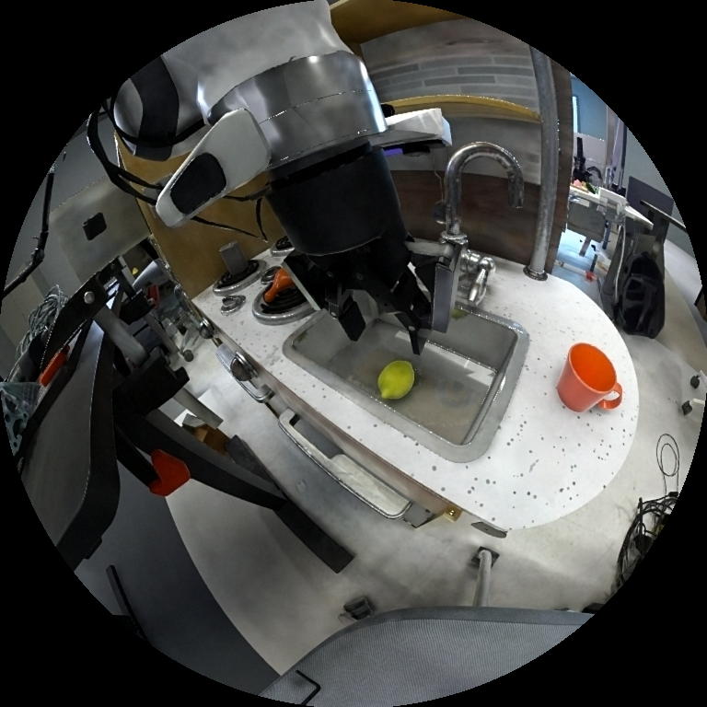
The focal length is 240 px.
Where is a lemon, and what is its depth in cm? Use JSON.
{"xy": [393, 379], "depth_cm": 26.6}
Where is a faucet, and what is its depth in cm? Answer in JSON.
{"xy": [471, 152], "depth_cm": 17.6}
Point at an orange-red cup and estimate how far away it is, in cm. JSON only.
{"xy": [590, 385], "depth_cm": 16.1}
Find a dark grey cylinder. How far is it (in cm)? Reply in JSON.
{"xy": [237, 260], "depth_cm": 43.5}
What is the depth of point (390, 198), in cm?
11.3
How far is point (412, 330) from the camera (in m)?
0.179
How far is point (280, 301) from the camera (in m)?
0.331
